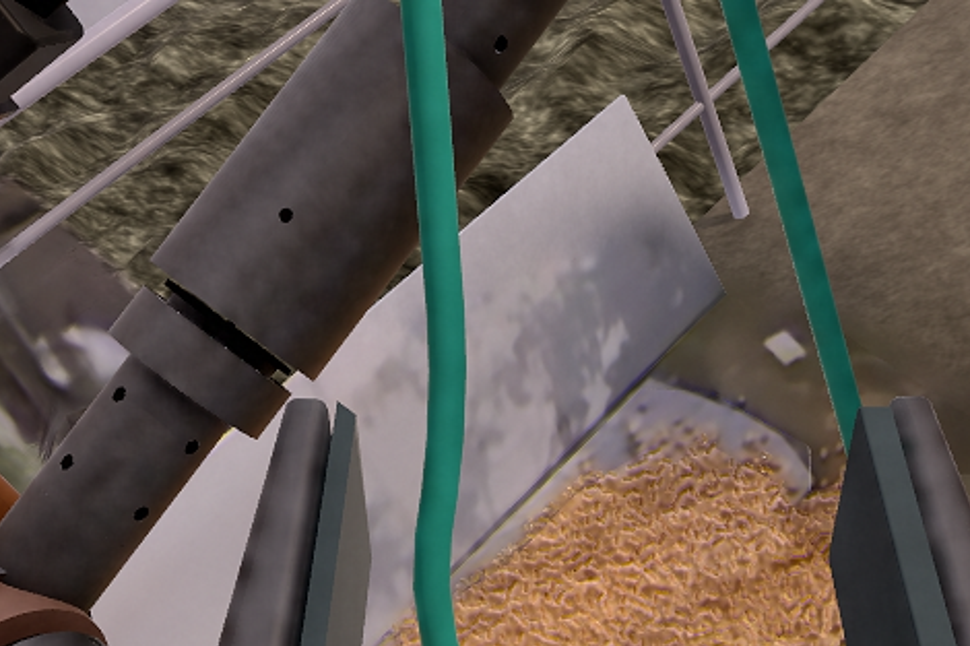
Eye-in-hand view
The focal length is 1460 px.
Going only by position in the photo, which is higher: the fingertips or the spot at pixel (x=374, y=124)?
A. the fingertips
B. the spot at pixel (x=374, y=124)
B
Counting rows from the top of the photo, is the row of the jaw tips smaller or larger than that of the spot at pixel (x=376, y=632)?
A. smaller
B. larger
A
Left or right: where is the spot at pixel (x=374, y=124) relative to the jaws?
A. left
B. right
A
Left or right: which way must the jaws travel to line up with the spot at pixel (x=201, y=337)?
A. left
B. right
A
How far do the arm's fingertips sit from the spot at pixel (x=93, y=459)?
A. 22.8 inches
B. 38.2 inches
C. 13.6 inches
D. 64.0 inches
C
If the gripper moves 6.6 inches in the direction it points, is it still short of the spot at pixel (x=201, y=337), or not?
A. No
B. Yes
B
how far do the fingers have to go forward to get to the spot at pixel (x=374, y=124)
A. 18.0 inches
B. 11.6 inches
B
